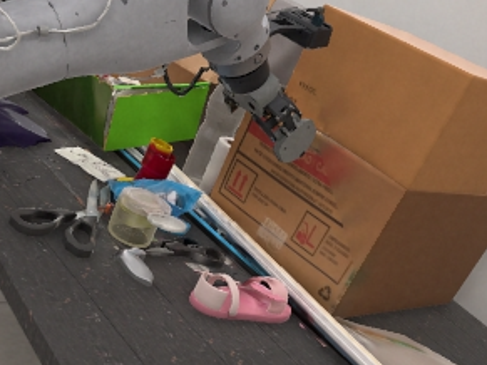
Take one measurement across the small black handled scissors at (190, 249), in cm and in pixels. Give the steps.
True size ≈ 9.5 cm
Endpoints: (161, 244), (225, 257)
Apparent size = √((225 - 161)² + (257 - 244)²) = 65 px
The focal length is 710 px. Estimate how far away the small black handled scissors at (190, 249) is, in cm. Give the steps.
Depth = focal length × true size / apparent size = 710 × 9.5 / 65 = 103.8 cm
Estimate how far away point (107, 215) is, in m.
1.000
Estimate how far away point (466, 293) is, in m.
1.234
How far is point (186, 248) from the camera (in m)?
0.978
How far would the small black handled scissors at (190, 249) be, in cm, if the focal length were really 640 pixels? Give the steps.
Depth = focal length × true size / apparent size = 640 × 9.5 / 65 = 93.5 cm
